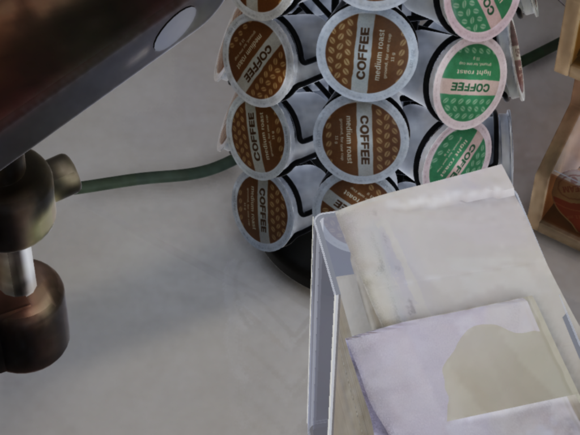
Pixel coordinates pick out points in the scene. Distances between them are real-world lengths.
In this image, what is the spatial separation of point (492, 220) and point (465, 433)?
12.0 cm

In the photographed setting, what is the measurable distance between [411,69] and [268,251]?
176mm

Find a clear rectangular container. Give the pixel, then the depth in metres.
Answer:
(323, 295), 0.653 metres

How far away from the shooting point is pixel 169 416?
787 mm

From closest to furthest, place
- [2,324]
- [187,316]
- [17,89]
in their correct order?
1. [17,89]
2. [2,324]
3. [187,316]

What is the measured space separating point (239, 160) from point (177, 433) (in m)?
0.156

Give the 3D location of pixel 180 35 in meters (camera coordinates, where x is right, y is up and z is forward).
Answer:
(-0.034, 0.057, 0.440)

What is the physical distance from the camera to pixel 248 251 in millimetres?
871

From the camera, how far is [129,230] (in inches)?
34.72

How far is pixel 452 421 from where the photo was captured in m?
0.572

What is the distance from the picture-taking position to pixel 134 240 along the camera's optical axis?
87.6 centimetres

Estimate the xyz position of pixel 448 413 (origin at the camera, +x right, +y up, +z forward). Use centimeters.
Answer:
(6.5, -8.0, 57.4)

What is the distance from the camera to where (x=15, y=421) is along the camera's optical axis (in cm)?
78.5

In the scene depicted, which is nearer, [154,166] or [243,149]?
[243,149]

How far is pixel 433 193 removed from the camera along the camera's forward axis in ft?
2.151

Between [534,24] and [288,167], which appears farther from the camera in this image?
[534,24]

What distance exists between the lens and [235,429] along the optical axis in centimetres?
78.2

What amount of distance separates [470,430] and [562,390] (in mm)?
44
